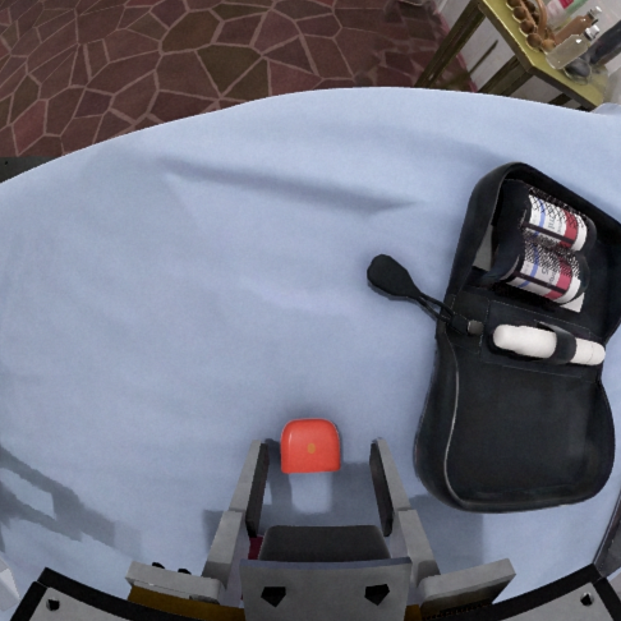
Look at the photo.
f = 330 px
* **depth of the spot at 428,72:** 0.624 metres.
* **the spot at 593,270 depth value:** 0.176 metres.
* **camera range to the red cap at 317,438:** 0.147 metres.
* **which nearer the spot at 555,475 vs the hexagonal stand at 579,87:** The spot at 555,475.
